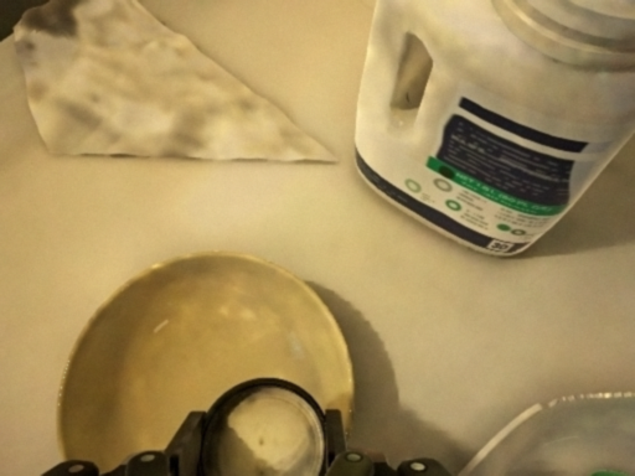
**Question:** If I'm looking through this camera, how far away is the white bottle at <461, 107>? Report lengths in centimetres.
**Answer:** 20.5 centimetres

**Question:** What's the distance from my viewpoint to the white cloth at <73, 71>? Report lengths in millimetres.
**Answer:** 348 millimetres

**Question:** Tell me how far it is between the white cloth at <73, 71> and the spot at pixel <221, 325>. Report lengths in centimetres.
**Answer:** 21.6 centimetres

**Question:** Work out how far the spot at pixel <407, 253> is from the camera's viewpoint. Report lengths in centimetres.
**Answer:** 31.2 centimetres

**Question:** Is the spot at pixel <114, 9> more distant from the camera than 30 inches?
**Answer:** No

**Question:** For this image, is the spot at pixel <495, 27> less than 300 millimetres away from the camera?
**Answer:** Yes

